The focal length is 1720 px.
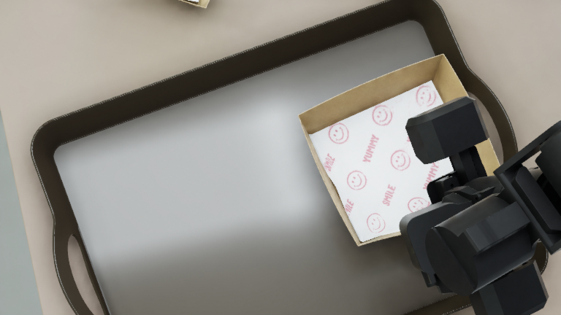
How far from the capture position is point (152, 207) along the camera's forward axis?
1.52 metres

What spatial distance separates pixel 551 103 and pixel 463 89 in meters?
0.10

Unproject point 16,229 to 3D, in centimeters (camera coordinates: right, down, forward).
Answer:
(-37.5, 10.2, 244.2)

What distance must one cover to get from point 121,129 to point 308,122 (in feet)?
0.56

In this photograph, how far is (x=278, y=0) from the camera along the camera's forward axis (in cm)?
158.4

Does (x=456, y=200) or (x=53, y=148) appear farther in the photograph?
(x=53, y=148)

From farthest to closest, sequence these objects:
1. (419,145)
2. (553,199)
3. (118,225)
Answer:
(118,225) > (419,145) > (553,199)

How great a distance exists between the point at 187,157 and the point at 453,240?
1.138ft

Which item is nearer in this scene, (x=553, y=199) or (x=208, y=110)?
(x=553, y=199)

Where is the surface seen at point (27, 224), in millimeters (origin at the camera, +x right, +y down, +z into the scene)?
(-223, 60, 1519)

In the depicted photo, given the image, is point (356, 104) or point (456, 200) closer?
point (456, 200)

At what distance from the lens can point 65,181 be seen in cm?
152.7

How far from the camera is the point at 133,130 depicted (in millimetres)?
1542

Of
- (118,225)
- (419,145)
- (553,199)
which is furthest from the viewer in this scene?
(118,225)

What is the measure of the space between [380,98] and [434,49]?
80mm

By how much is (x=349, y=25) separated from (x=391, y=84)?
75 mm

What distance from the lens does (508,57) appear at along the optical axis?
1.57 metres

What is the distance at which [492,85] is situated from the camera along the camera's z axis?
1565mm

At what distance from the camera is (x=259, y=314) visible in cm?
149.8

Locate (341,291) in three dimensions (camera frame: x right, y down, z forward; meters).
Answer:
(0.053, 0.117, 1.505)

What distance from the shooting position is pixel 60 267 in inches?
58.18

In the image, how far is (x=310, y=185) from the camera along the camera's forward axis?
1531 mm

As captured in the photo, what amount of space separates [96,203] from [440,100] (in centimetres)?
31.8
